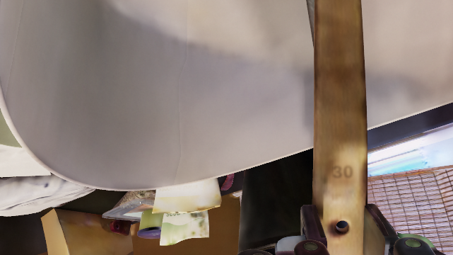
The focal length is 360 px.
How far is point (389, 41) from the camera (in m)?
0.220
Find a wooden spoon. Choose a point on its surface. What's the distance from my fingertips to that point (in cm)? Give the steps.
Where the fingertips would meet: at (337, 221), depth ≈ 17.0 cm
Wooden spoon: at (330, 180), depth ≈ 16.2 cm
Forward = object depth - fingertip depth = 16.2 - 17.0 = -0.8 cm
Right of the fingertips ≈ -0.5 cm
Down from the fingertips ≈ -2.0 cm
Total distance = √(forward² + right² + down²) = √((-0.8)² + (-0.5)² + (-2.0)²) = 2.2 cm
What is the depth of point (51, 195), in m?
0.822
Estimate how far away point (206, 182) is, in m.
0.713
